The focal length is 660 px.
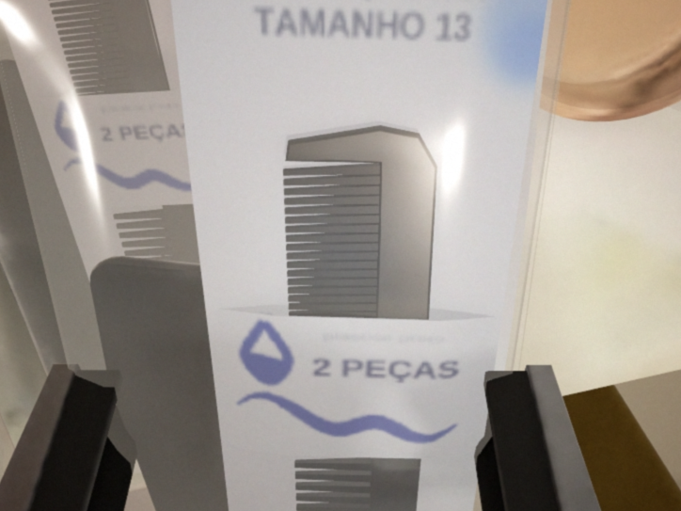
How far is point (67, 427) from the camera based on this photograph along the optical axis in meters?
0.111

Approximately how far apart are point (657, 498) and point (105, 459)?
0.609 m

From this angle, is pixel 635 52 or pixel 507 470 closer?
pixel 507 470

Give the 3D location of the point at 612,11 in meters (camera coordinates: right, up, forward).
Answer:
(0.072, 0.065, 0.176)

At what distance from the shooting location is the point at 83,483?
0.104 m

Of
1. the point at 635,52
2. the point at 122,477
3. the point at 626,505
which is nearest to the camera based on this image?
the point at 122,477

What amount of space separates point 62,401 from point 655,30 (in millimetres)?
171

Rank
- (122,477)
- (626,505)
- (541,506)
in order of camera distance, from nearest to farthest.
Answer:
1. (541,506)
2. (122,477)
3. (626,505)

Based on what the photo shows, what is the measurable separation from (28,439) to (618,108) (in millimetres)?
158

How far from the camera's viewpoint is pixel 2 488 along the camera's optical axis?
0.103 meters

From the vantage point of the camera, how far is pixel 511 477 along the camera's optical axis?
4.12 inches

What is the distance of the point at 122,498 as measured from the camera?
4.76 inches

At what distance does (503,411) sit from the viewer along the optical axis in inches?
4.44

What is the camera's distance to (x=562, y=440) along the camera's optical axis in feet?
0.354

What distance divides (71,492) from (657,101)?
164mm

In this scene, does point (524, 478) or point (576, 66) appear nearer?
point (524, 478)

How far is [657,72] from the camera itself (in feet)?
0.596

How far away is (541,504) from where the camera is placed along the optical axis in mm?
102

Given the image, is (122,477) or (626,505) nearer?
(122,477)

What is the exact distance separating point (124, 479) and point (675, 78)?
166mm

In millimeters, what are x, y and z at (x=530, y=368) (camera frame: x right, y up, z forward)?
(34, -20, 118)

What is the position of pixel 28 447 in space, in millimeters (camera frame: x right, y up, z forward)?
(-50, -31, 108)
